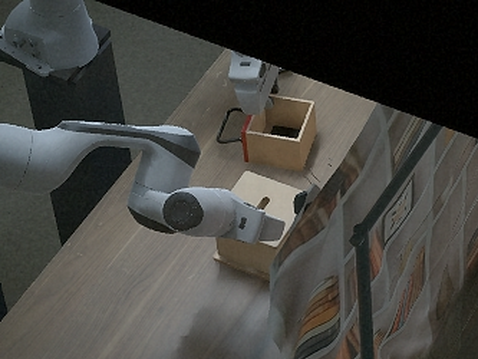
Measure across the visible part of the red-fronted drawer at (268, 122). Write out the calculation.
True size ≈ 14.5 cm
Opposite edges: (261, 164), (273, 94)
Apparent size = √((273 − 261)² + (164 − 94)²) = 71 px
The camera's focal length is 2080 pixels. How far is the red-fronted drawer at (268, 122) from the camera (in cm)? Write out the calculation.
Distance from the camera = focal length × true size ÷ apparent size = 2080 × 14.5 ÷ 71 = 424.8 cm
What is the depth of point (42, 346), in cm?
392.6
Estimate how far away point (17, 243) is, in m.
5.244
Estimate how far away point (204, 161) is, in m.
4.224
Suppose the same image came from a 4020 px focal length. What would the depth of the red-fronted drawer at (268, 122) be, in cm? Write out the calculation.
Distance from the camera = focal length × true size ÷ apparent size = 4020 × 14.5 ÷ 71 = 821.0 cm
